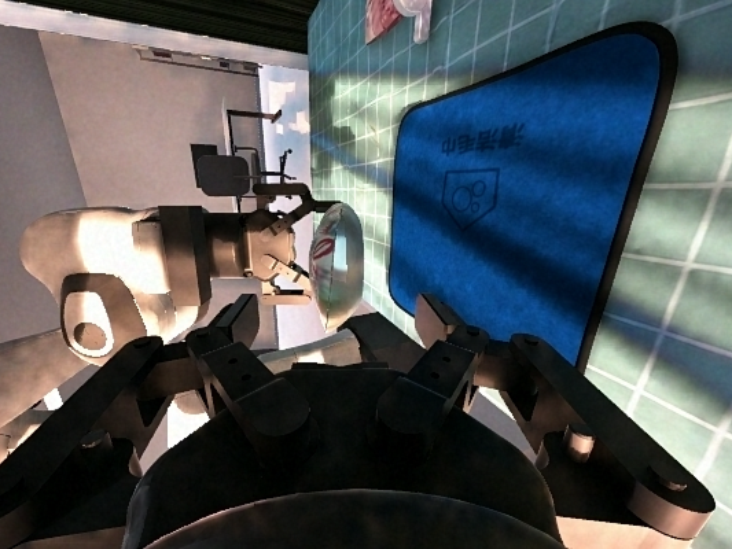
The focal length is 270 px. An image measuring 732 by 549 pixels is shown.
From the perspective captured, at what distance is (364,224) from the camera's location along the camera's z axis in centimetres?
55.0

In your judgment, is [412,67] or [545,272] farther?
[412,67]

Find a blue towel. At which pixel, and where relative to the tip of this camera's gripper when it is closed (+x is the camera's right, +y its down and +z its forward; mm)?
[506,203], offset (151, -86, 132)

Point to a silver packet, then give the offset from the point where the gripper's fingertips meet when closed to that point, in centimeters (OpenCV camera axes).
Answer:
(339, 242), offset (-0.1, -3.8, 2.0)

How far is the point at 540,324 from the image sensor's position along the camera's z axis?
27.0 centimetres

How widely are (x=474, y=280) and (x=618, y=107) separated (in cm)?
18.0

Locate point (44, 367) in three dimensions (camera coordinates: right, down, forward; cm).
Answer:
(-43.2, 12.5, 32.0)

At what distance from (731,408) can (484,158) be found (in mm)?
248

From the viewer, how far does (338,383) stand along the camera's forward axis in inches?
3.05

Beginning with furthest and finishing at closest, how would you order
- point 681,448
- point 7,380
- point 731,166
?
point 7,380
point 681,448
point 731,166

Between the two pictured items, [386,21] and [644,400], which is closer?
[644,400]

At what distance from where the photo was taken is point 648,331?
0.21 metres

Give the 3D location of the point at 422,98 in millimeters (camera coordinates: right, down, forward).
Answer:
(70, -235, 374)

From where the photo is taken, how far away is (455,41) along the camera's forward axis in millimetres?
318

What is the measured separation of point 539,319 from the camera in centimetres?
27.0

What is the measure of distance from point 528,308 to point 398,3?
366 millimetres

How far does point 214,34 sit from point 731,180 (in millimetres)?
1448

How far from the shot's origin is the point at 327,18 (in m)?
0.59

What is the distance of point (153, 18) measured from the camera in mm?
875
